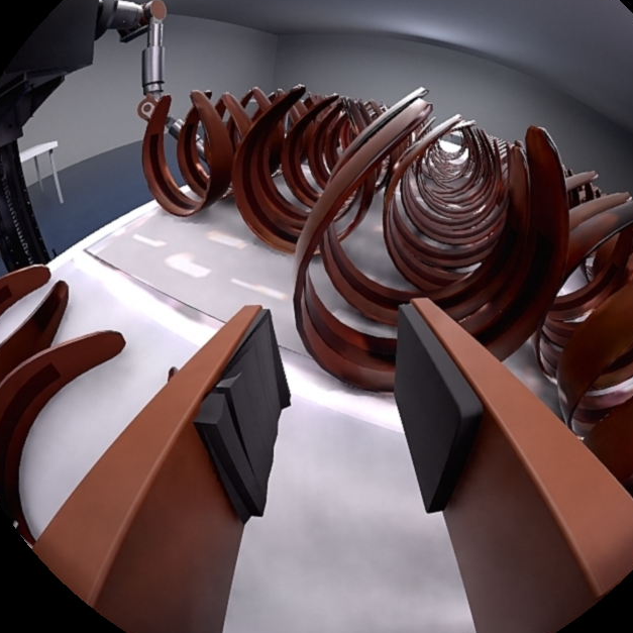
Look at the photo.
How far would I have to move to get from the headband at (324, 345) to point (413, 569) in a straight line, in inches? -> ~5 inches
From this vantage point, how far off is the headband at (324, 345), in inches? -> ~6 inches
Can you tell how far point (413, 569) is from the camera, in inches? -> ~3 inches
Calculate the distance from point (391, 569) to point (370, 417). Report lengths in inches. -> ~3 inches
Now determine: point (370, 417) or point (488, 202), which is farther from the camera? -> point (488, 202)
